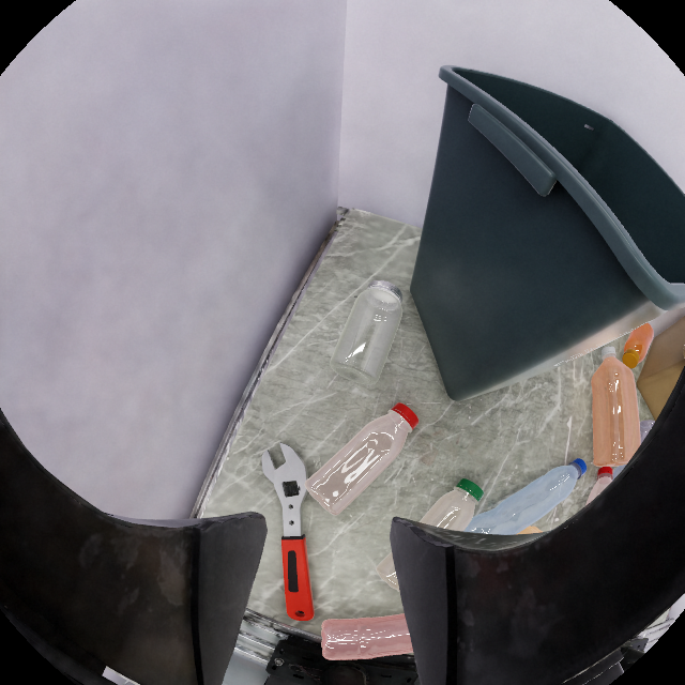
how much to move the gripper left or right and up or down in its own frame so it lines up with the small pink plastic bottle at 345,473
Right by 0.9 cm / down by 14.0 cm.

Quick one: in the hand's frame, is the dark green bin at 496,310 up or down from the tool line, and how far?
Up by 5.2 cm.

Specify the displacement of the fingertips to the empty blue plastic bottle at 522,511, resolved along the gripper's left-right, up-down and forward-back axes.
Right by 24.0 cm / down by 20.1 cm / forward by 15.1 cm.

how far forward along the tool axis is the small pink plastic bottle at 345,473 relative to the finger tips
19.1 cm.

